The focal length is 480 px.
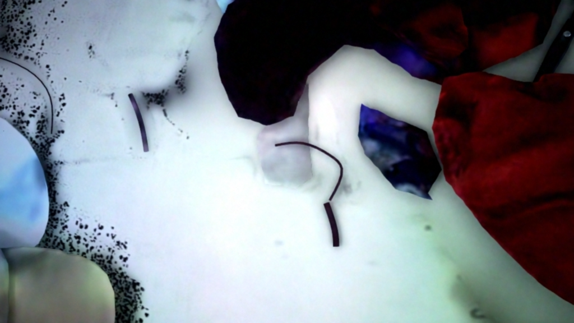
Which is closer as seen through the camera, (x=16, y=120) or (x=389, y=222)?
(x=389, y=222)

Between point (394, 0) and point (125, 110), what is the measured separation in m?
0.477

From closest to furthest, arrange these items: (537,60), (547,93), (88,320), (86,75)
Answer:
(547,93), (537,60), (88,320), (86,75)

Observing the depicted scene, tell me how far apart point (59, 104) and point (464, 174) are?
0.698m

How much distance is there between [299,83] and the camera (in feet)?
2.340

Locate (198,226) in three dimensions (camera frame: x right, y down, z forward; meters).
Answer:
(-0.140, 0.103, 0.757)

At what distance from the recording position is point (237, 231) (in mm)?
738

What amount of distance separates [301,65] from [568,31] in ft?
1.189

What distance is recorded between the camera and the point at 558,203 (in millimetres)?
543

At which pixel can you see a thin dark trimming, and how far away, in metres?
[341,177], 0.689 metres

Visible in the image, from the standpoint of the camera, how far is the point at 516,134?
1.862 feet

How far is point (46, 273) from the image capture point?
773 mm

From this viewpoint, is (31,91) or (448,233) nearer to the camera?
(448,233)

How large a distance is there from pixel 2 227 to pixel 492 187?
0.810 meters

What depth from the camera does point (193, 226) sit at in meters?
0.760

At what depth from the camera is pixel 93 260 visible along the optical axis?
804 mm

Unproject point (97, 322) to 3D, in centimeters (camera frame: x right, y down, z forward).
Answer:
(-29.2, 24.9, 73.9)

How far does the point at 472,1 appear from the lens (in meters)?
0.645
